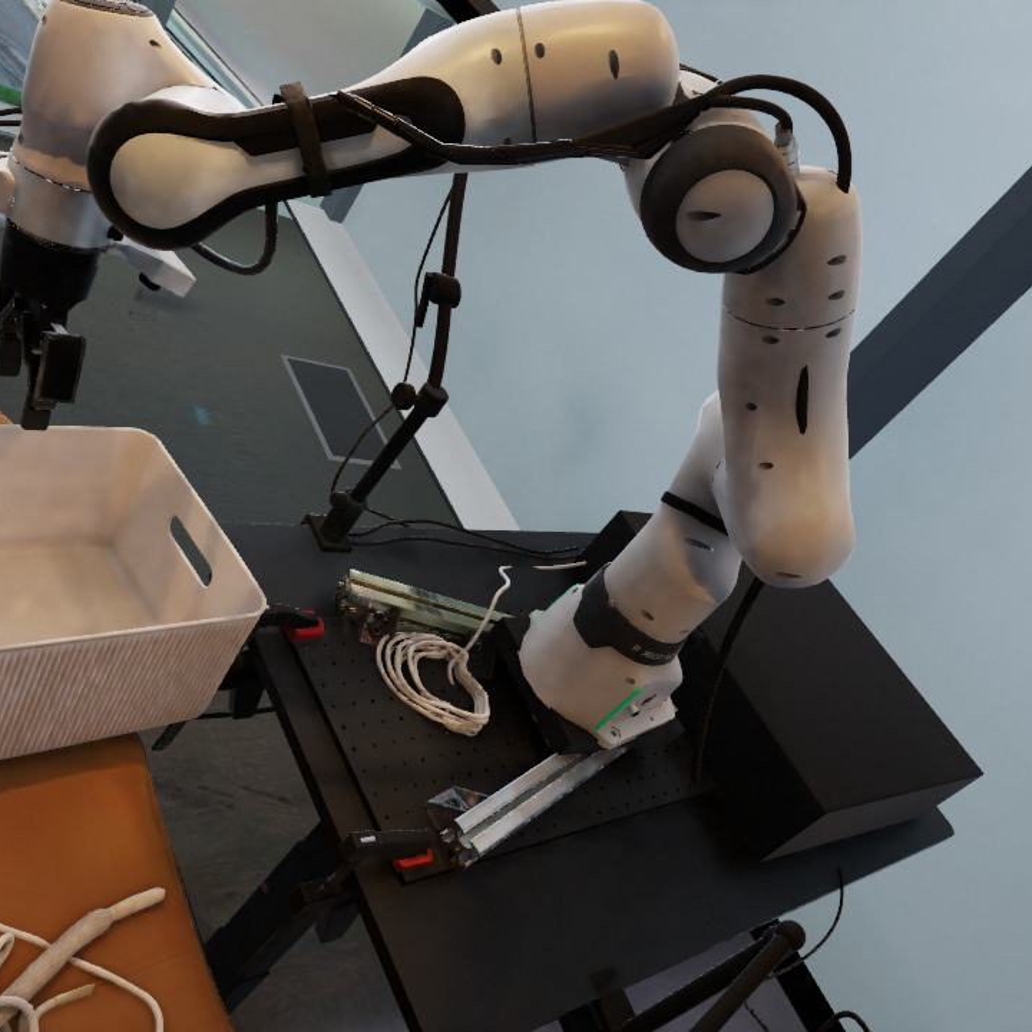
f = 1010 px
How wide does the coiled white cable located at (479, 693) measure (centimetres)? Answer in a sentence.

The coiled white cable located at (479, 693) is roughly 14.1 cm across.

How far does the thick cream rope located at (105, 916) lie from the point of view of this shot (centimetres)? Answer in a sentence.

The range from the camera to the thick cream rope located at (105, 916) is 85.6 cm.

